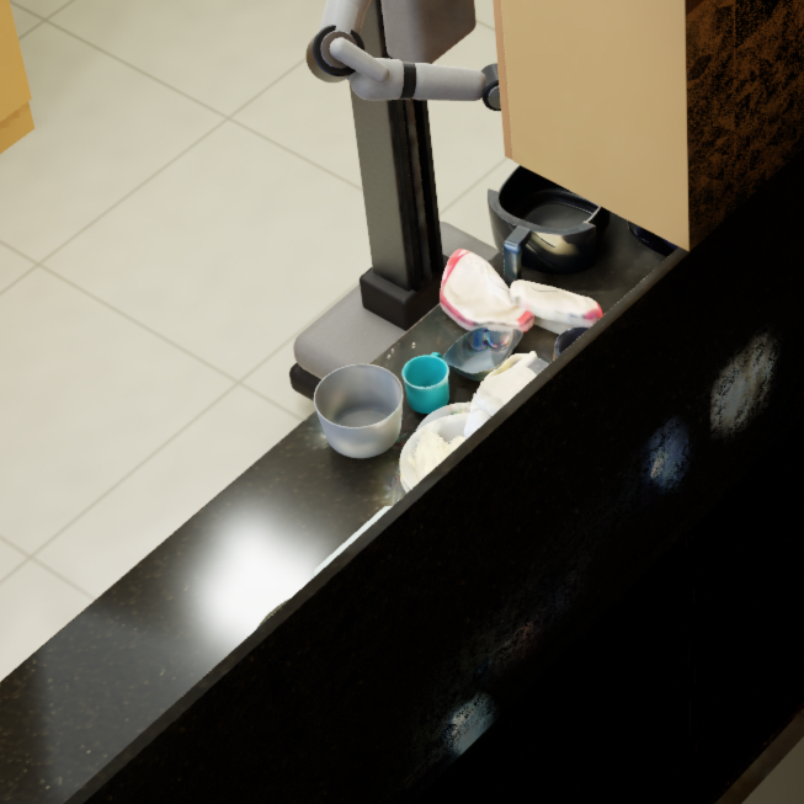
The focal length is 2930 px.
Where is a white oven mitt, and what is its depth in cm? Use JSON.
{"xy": [463, 277], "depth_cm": 493.5}
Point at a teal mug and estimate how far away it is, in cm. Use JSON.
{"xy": [430, 384], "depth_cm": 479.0}
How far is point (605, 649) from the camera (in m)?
4.546
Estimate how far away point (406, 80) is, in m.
4.870
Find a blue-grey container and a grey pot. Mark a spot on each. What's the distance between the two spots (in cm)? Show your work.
Blue-grey container: at (482, 346), depth ≈ 484.0 cm
Grey pot: at (362, 411), depth ≈ 475.5 cm
Difference across the image ≈ 22.1 cm
Depth difference = 484.0 - 475.5 = 8.5 cm
Total distance = sqrt(difference across the image^2 + depth difference^2) = sqrt(22.1^2 + 8.5^2) = 23.7 cm
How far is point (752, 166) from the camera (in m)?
4.199
